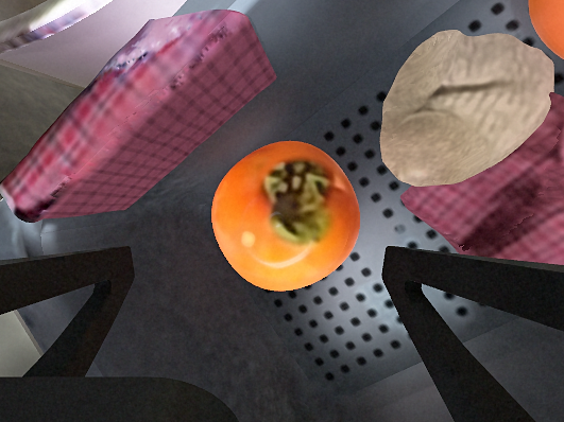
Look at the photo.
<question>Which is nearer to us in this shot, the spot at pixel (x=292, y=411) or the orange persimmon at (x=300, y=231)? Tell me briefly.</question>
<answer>The nearer one is the orange persimmon at (x=300, y=231).</answer>
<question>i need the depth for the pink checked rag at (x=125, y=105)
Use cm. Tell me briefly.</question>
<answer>It's about 8 centimetres away.</answer>
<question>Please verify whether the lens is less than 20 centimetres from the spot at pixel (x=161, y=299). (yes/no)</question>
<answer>yes</answer>
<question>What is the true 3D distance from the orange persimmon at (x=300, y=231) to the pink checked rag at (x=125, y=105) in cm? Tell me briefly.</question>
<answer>About 9 centimetres, straight-line.</answer>
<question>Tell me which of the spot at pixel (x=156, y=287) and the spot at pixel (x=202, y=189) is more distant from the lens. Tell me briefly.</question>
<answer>The spot at pixel (x=202, y=189) is the farther one.</answer>
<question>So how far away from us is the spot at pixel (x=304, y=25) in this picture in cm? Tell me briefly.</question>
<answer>About 9 centimetres.</answer>
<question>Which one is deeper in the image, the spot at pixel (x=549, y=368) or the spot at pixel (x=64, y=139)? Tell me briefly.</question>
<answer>The spot at pixel (x=549, y=368) is the more distant one.</answer>
